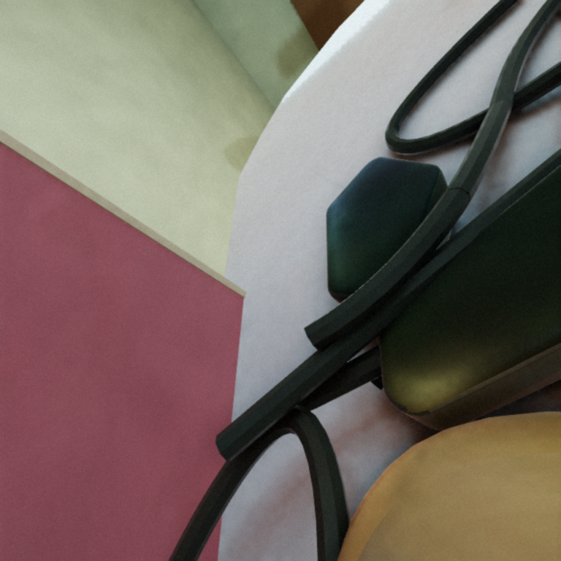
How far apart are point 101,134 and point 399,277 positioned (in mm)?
1519

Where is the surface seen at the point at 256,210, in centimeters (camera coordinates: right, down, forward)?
(-1.4, -4.0, 14.4)

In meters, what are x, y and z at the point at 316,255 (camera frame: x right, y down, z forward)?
(0.012, -0.009, 0.086)

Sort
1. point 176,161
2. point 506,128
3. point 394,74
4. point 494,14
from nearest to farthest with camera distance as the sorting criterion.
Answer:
point 506,128 → point 494,14 → point 394,74 → point 176,161

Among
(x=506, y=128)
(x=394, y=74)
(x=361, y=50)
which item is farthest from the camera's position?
(x=361, y=50)

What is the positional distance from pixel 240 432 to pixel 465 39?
13.4cm

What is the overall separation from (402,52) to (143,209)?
129.1 centimetres

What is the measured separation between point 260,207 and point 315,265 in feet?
0.241

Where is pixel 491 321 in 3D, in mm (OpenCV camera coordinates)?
(26, 5, 31)

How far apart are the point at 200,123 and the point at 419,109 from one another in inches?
75.80

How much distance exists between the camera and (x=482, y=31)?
0.085 meters

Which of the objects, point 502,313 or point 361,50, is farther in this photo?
point 361,50

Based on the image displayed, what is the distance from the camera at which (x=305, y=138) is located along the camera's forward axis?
0.152 m

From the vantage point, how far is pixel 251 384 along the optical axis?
7.5cm

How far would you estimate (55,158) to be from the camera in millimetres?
973

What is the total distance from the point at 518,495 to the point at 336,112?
0.536 feet

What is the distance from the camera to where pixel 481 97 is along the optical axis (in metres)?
0.073

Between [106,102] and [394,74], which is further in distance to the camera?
[106,102]

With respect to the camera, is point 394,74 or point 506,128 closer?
point 506,128

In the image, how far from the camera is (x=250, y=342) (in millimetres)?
85

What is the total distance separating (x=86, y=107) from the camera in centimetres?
112.3

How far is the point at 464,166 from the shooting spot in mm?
46

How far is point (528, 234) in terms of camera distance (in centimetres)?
3.4
